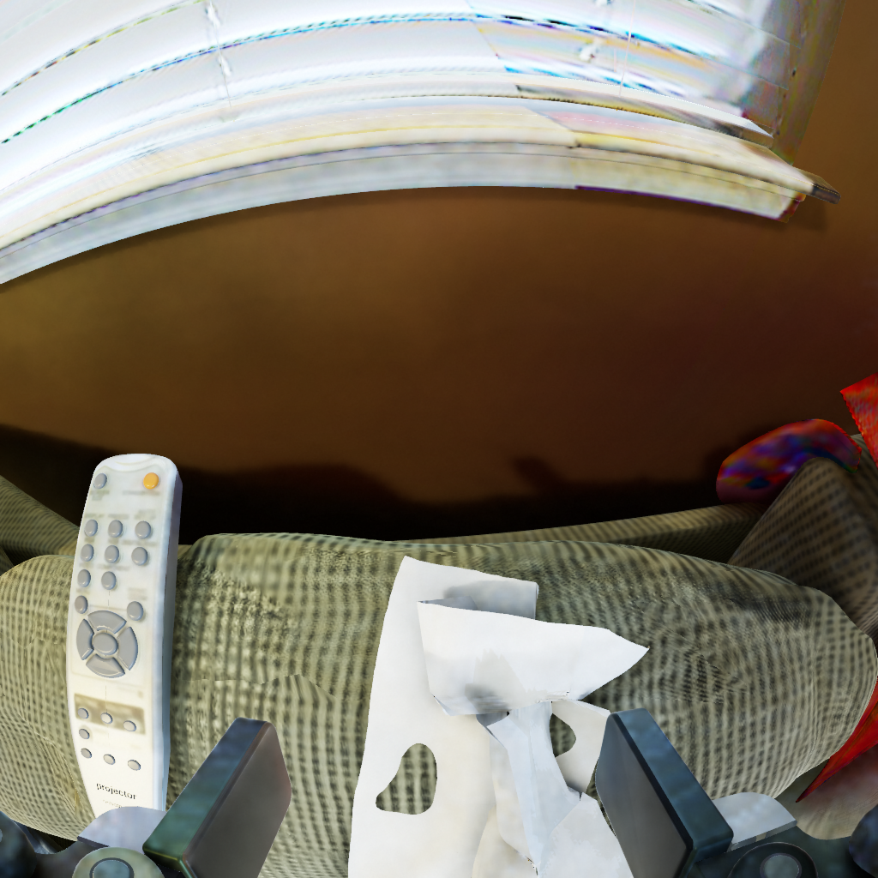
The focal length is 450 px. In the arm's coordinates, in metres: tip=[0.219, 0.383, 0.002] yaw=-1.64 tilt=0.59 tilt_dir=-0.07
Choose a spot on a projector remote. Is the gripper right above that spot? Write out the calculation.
Projector remote: pixel (117, 589)
Going straight down, the gripper lands at: (441, 735)
Gap right in the picture ≈ -0.123 m
Gap up in the picture ≈ 0.038 m
Picture right, in the arm's axes = (cos(yaw), sin(yaw)) = (cos(-1.64), sin(-1.64)) = (-0.069, -0.998)
Picture up, in the arm's axes = (-sin(yaw), cos(yaw)) = (0.998, -0.069)
Move = gap right × picture right + gap up × picture up = -0.123 × (-0.069, -0.998) + 0.038 × (0.998, -0.069) = (0.046, 0.120) m
Target = tip + move = (0.219, 0.383) + (0.046, 0.120) = (0.265, 0.503) m
Length of the move = √(0.046² + 0.120²) = 0.129 m
Lined up (within 0.02 m)? 0.129 ≥ 0.02, so no
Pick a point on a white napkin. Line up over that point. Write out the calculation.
White napkin: pixel (443, 617)
Going straight down, the gripper lands at: (441, 735)
Gap right in the picture ≈ 0.001 m
Gap up in the picture ≈ 0.031 m
Picture right, in the arm's axes = (cos(yaw), sin(yaw)) = (cos(-1.64), sin(-1.64)) = (-0.069, -0.998)
Picture up, in the arm's axes = (-sin(yaw), cos(yaw)) = (0.998, -0.069)
Move = gap right × picture right + gap up × picture up = 0.001 × (-0.069, -0.998) + 0.031 × (0.998, -0.069) = (0.031, -0.003) m
Target = tip + move = (0.219, 0.383) + (0.031, -0.003) = (0.250, 0.380) m
Length of the move = √(0.031² + (-0.003)²) = 0.031 m
Already lined up (within 0.02 m)? 0.031 ≥ 0.02, so no
